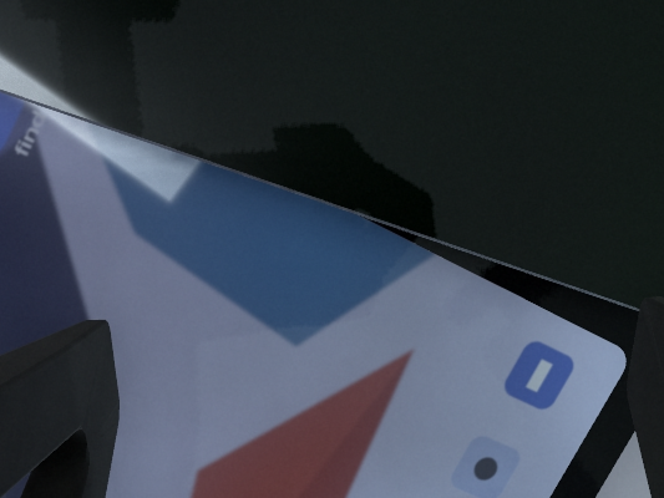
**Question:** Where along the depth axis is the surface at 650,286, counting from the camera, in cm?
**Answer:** 16cm

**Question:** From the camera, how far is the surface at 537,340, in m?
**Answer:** 0.16m

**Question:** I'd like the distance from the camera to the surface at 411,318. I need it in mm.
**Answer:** 158mm

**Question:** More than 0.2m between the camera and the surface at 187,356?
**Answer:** no

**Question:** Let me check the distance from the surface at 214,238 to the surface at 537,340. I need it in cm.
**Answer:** 6cm

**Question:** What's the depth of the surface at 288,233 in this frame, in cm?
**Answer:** 15cm

